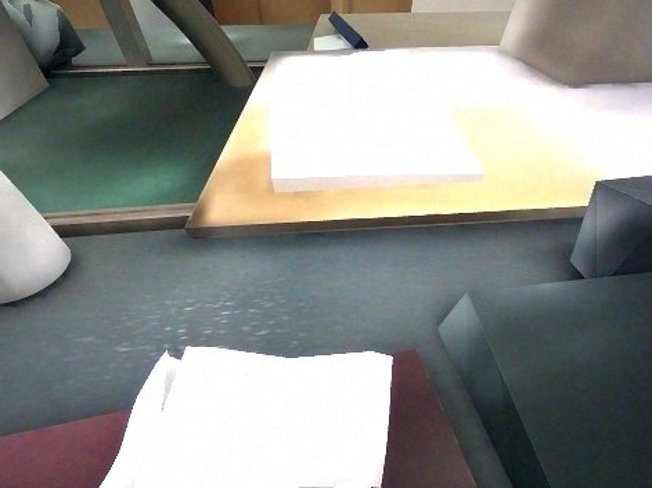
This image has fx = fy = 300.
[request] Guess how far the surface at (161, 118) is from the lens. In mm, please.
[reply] Roughly 439 mm from the viewpoint.
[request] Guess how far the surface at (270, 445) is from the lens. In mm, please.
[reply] Estimated at 75 mm.
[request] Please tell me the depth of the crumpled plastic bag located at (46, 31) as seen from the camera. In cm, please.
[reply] Around 52.0 cm.
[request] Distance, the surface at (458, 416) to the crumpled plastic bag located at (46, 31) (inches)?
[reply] Approximately 29.3 in.
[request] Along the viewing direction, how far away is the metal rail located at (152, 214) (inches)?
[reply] The depth is 10.4 in.
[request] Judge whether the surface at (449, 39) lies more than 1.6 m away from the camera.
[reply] No.
